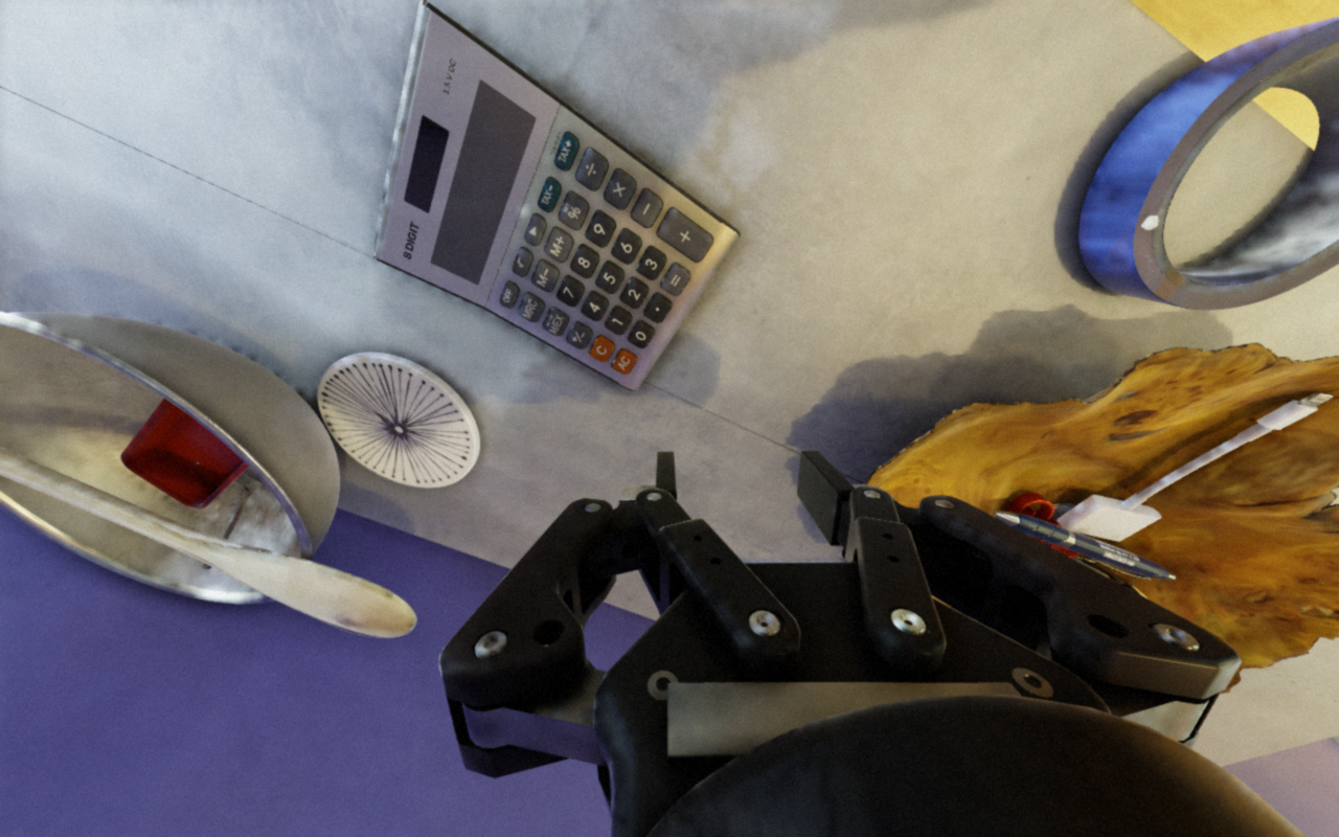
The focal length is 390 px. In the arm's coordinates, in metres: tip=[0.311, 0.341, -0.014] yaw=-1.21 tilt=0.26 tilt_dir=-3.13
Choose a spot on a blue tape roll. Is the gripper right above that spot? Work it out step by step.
Blue tape roll: pixel (1292, 239)
Spot straight below the gripper: (727, 389)
Error right in the picture: about 0.225 m
Error up in the picture: about 0.086 m
Picture right, in the arm's axes = (cos(yaw), sin(yaw)) = (cos(-1.21), sin(-1.21)) = (0.353, -0.936)
Picture up, in the arm's axes = (-sin(yaw), cos(yaw)) = (0.936, 0.353)
Move = error right * picture right + error up * picture up = 0.225 * (0.353, -0.936) + 0.086 * (0.936, 0.353) = (0.160, -0.180) m
New position = tip + move = (0.311, 0.341) + (0.160, -0.180) = (0.471, 0.161) m
Distance to move = sqrt(0.160^2 + (-0.180)^2) = 0.241 m
Lined up (within 0.02 m)? 0.241 >= 0.02, so no
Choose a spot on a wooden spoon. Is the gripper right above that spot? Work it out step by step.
Wooden spoon: pixel (353, 614)
Spot straight below the gripper: (727, 389)
Error right in the picture: about -0.225 m
Error up in the picture: about -0.124 m
Picture right, in the arm's axes = (cos(yaw), sin(yaw)) = (cos(-1.21), sin(-1.21)) = (0.353, -0.936)
Picture up, in the arm's axes = (-sin(yaw), cos(yaw)) = (0.936, 0.353)
Move = error right * picture right + error up * picture up = -0.225 * (0.353, -0.936) + (-0.124) * (0.936, 0.353) = (-0.195, 0.167) m
New position = tip + move = (0.311, 0.341) + (-0.195, 0.167) = (0.116, 0.508) m
Distance to move = sqrt((-0.195)^2 + 0.167^2) = 0.257 m
Lined up (within 0.02 m)? 0.257 >= 0.02, so no
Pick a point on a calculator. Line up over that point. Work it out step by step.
Calculator: pixel (615, 263)
Spot straight below the gripper: (727, 389)
Error right in the picture: about -0.060 m
Error up in the picture: about 0.072 m
Picture right, in the arm's axes = (cos(yaw), sin(yaw)) = (cos(-1.21), sin(-1.21)) = (0.353, -0.936)
Picture up, in the arm's axes = (-sin(yaw), cos(yaw)) = (0.936, 0.353)
Move = error right * picture right + error up * picture up = -0.060 * (0.353, -0.936) + 0.072 * (0.936, 0.353) = (0.046, 0.082) m
New position = tip + move = (0.311, 0.341) + (0.046, 0.082) = (0.357, 0.423) m
Distance to move = sqrt(0.046^2 + 0.082^2) = 0.094 m
Already lined up (within 0.02 m)? 0.094 >= 0.02, so no
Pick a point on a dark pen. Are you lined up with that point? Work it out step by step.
Dark pen: pixel (1089, 544)
Spot straight below the gripper: (727, 389)
Error right in the picture: about 0.211 m
Error up in the picture: about -0.072 m
Picture right, in the arm's axes = (cos(yaw), sin(yaw)) = (cos(-1.21), sin(-1.21)) = (0.353, -0.936)
Picture up, in the arm's axes = (-sin(yaw), cos(yaw)) = (0.936, 0.353)
Move = error right * picture right + error up * picture up = 0.211 * (0.353, -0.936) + (-0.072) * (0.936, 0.353) = (0.007, -0.223) m
New position = tip + move = (0.311, 0.341) + (0.007, -0.223) = (0.318, 0.118) m
Distance to move = sqrt(0.007^2 + (-0.223)^2) = 0.223 m
Lined up (within 0.02 m)? 0.223 >= 0.02, so no
